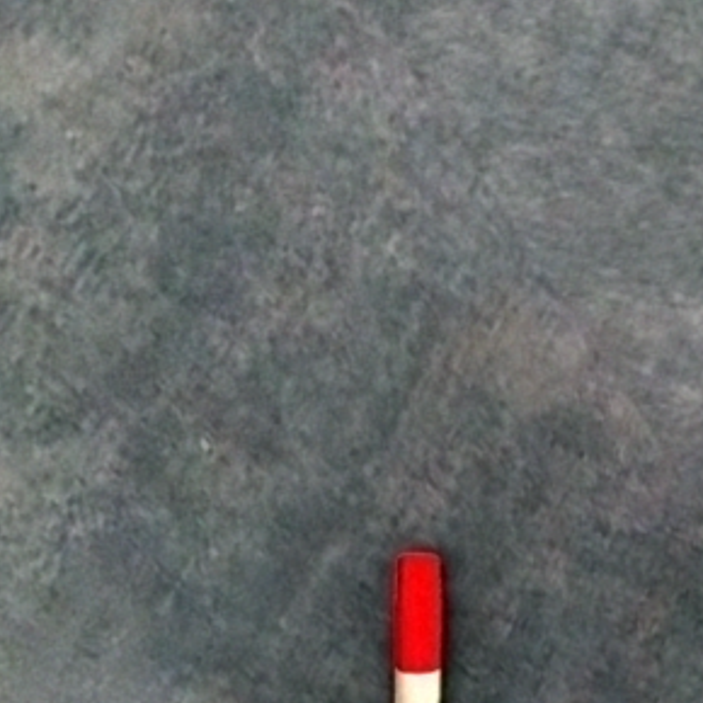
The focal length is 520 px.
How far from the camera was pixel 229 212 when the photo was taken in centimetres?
22.7

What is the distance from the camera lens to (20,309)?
22.3cm

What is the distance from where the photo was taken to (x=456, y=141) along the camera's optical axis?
22.6cm

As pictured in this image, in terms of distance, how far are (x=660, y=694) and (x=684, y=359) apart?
0.408ft

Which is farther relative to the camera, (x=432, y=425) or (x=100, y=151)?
(x=100, y=151)

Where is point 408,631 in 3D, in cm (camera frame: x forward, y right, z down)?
(15.7, 2.1, 9.6)

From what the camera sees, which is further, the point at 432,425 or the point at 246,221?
the point at 246,221

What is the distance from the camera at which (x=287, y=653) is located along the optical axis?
0.568 ft

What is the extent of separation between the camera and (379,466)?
7.48 inches

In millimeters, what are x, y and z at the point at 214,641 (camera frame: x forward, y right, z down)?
(177, -47, 108)

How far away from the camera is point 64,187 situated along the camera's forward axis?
237mm

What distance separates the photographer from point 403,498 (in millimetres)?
185

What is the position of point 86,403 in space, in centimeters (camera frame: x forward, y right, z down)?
(20.9, -9.7, 2.5)

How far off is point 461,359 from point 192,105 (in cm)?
15.2

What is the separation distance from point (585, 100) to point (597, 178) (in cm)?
3.4

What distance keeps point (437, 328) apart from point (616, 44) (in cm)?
14.4

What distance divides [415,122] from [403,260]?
0.195 ft

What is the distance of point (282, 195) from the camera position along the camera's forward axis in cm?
22.7

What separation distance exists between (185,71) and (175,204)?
0.191 feet

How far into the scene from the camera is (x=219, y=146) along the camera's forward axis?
0.773ft
